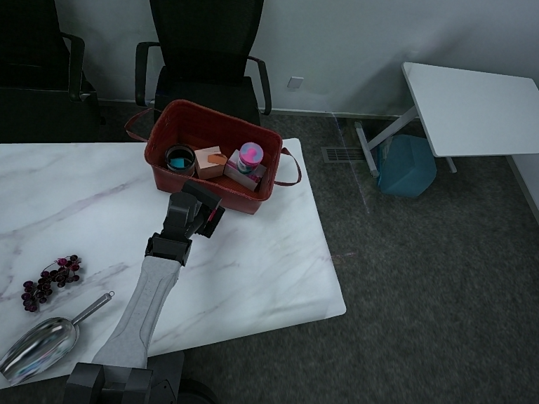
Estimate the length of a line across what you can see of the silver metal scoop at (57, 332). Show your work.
True span ≈ 9.4 cm
Edge pixels: (47, 319), (70, 349)
Span in the image = sqrt((70 - 47)^2 + (349 - 319)^2) = 38 px
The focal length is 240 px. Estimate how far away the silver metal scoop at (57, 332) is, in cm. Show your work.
Depth = focal length * true span / span in the image = 240 * 9.4 / 38 = 59.4 cm
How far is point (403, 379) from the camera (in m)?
1.554
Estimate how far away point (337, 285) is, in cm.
86.9
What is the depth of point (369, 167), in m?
2.049
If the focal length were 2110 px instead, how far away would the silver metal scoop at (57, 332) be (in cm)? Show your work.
Depth = focal length * true span / span in the image = 2110 * 9.4 / 38 = 521.9 cm
